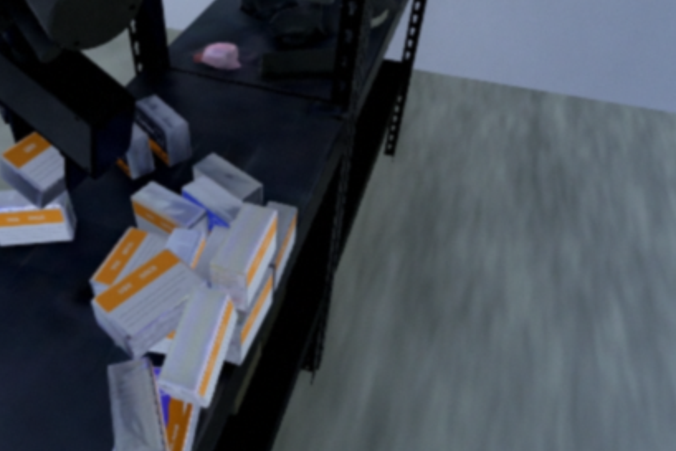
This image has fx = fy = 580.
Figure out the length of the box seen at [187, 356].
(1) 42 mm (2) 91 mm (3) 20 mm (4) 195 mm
(2)
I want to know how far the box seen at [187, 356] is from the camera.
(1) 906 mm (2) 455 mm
(2)
